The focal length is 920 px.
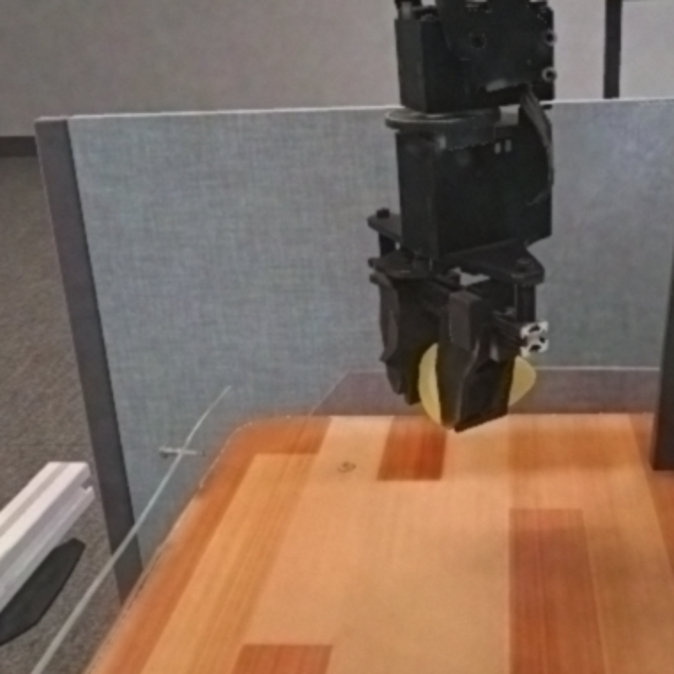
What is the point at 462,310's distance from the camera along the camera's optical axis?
291 millimetres

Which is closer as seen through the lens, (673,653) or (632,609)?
(673,653)

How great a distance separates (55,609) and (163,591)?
3.148 ft

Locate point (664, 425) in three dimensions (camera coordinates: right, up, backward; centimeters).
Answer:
(14.1, -3.8, -38.2)

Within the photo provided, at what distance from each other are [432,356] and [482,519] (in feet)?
0.256

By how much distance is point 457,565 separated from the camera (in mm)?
341

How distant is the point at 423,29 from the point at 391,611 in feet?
0.636

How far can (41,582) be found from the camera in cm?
39.3

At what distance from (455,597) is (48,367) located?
181.6cm

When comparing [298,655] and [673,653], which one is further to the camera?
[298,655]

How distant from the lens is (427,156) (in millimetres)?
291

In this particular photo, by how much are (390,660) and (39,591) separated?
162mm

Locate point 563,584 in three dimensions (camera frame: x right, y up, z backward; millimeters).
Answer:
(82, -89, -323)

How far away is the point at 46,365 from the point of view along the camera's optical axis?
6.674ft

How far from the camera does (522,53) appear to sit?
0.908 feet

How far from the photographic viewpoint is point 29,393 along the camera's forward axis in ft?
6.224

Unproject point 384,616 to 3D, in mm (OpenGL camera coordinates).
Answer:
(17, -97, -318)

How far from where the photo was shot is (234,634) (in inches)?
12.55

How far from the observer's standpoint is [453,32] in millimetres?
269

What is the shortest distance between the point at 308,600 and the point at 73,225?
292 millimetres
